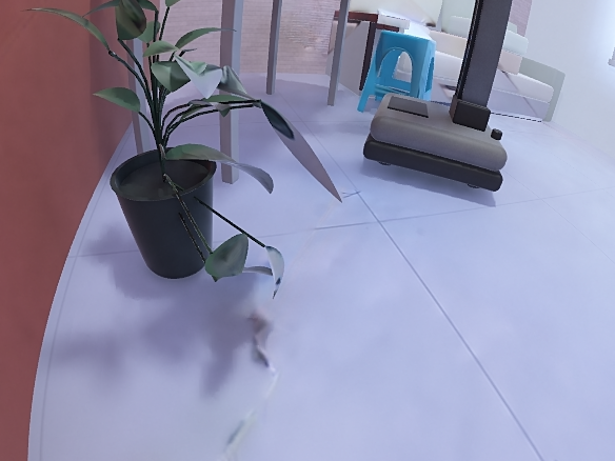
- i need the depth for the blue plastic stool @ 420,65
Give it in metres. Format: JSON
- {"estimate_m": 1.39}
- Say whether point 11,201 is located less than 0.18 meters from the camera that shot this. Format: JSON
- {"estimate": false}
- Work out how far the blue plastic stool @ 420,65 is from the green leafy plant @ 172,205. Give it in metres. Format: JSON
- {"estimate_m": 1.43}
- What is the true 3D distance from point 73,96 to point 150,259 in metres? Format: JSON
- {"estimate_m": 0.52}
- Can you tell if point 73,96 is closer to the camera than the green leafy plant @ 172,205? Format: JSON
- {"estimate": false}
